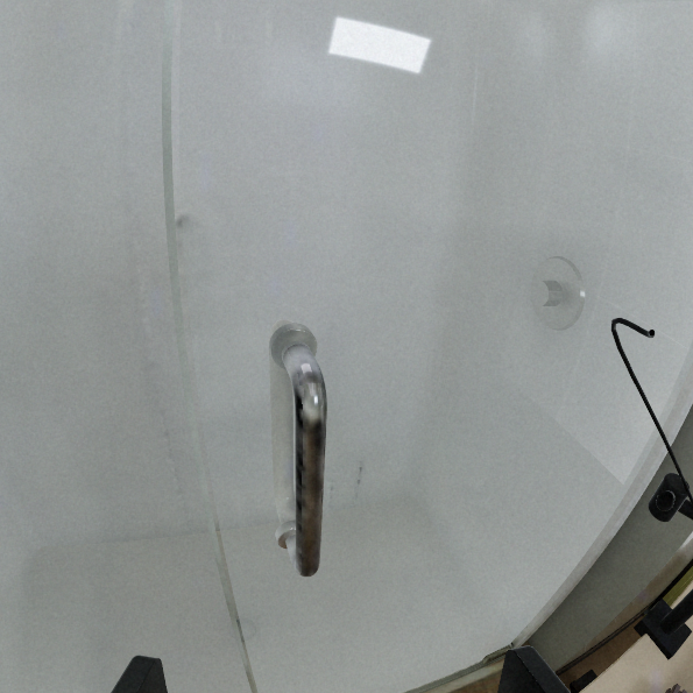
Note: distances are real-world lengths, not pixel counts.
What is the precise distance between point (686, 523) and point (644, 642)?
11.51 inches

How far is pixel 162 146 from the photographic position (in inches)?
7.95

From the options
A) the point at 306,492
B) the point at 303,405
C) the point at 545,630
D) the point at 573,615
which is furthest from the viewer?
the point at 545,630

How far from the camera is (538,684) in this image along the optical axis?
0.209 feet

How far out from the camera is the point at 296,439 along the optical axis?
0.897 feet

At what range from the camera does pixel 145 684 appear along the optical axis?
62 mm

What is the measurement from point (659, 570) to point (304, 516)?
824 millimetres

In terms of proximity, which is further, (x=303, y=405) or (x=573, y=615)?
(x=573, y=615)

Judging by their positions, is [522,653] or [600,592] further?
[600,592]

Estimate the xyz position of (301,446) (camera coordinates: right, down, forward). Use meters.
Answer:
(-0.030, 0.066, 0.271)

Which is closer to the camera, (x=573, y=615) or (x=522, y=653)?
(x=522, y=653)

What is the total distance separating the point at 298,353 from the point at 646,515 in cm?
83.6

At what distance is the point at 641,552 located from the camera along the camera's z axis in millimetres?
669

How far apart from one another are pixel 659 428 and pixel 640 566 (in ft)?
1.98

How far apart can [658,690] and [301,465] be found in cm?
60.8

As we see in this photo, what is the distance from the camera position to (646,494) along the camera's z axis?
67.6 cm

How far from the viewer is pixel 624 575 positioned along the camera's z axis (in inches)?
27.54

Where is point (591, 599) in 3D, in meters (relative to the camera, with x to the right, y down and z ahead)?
(0.617, 0.601, 0.782)

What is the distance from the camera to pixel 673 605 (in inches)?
17.50

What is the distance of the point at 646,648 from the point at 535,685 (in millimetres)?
626

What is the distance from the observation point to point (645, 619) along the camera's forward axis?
0.42 m

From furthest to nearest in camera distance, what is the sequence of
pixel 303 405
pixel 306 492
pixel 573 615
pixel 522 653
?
pixel 573 615 > pixel 306 492 > pixel 303 405 > pixel 522 653

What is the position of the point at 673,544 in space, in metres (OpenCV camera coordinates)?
(0.661, 0.373, 0.594)
